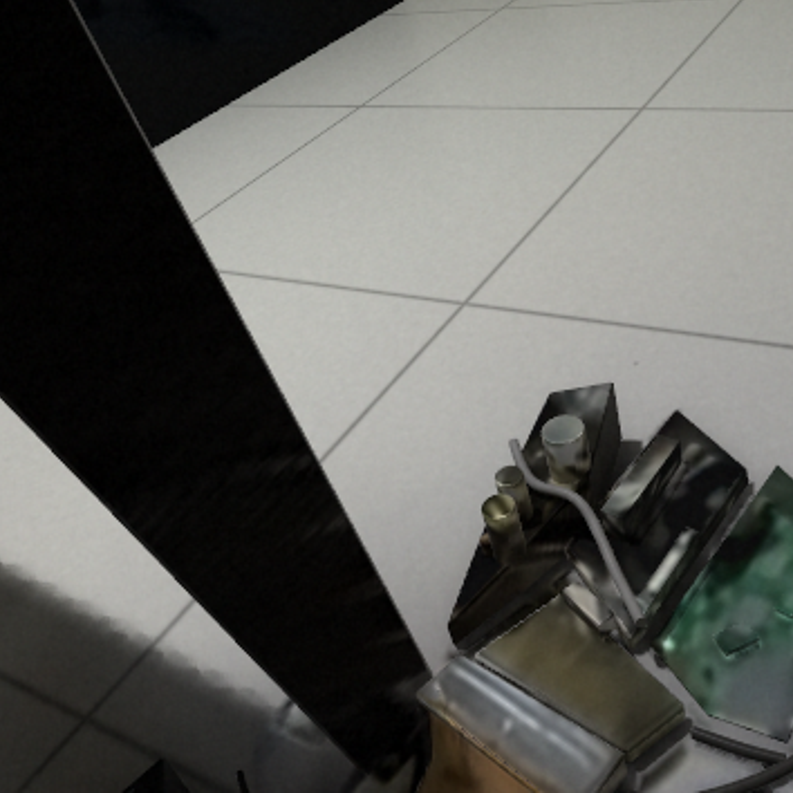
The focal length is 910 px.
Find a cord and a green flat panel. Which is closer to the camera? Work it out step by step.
Cord: pixel (744, 749), depth ≈ 39.3 cm
Green flat panel: pixel (789, 547), depth ≈ 48.1 cm
Depths: 39.3 < 48.1
Answer: cord
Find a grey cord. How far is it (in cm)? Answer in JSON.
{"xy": [514, 446], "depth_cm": 52.1}
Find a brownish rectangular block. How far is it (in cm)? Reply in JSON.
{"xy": [532, 686], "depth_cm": 42.9}
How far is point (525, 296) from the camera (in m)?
0.742
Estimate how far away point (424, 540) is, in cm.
53.9
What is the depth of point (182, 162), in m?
1.169
